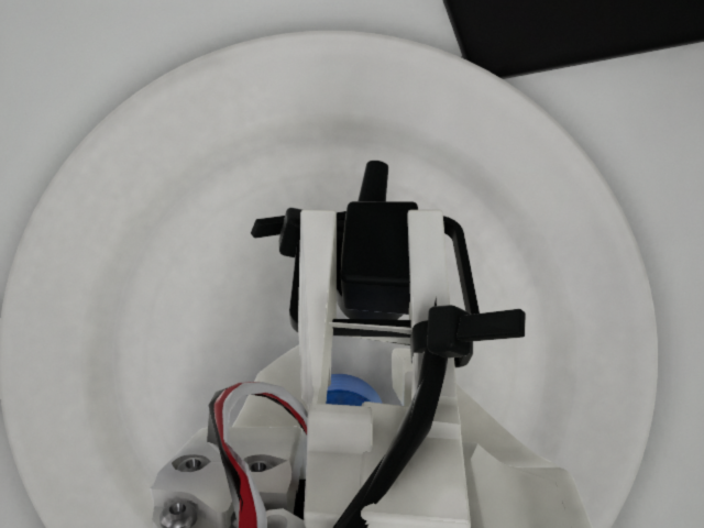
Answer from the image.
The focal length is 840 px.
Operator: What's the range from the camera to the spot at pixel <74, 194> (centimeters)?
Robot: about 21.5cm
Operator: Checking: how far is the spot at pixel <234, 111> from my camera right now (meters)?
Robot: about 0.217m
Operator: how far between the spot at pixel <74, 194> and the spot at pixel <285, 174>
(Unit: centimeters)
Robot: about 5.5cm
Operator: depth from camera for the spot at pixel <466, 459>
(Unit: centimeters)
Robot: about 12.5cm
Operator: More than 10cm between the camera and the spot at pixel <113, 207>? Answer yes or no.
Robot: yes
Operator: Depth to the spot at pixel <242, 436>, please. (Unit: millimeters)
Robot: about 135mm
